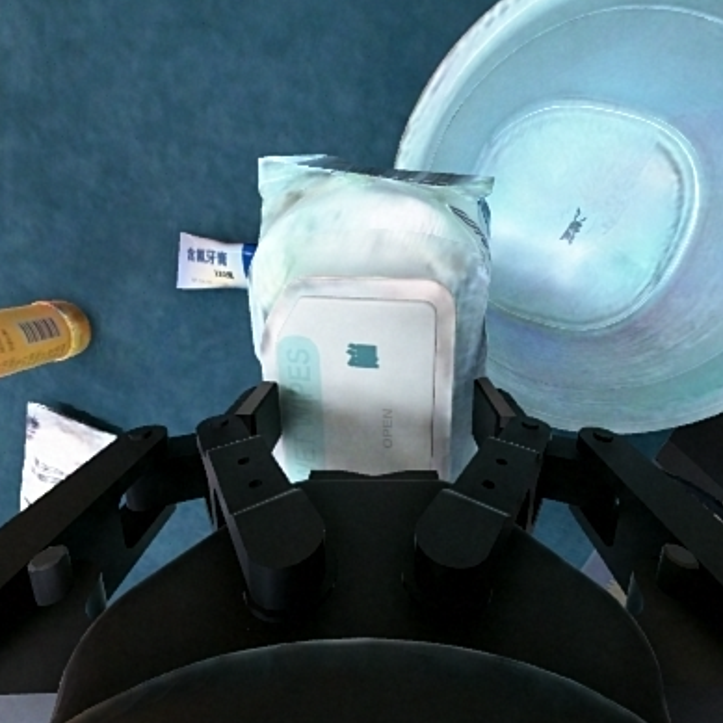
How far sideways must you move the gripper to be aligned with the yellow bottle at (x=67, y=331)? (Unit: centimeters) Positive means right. -31.6
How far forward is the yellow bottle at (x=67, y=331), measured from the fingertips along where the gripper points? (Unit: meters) 0.208
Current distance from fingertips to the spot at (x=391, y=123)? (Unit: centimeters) 23.6
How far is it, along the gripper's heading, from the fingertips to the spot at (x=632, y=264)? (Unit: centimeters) 13.8
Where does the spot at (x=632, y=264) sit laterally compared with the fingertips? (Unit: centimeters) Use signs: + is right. 20.0
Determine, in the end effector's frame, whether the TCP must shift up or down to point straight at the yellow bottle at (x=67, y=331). down
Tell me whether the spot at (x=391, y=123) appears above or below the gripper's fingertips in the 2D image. above
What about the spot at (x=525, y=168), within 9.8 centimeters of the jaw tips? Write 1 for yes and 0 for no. 0
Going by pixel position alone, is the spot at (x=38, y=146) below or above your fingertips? above
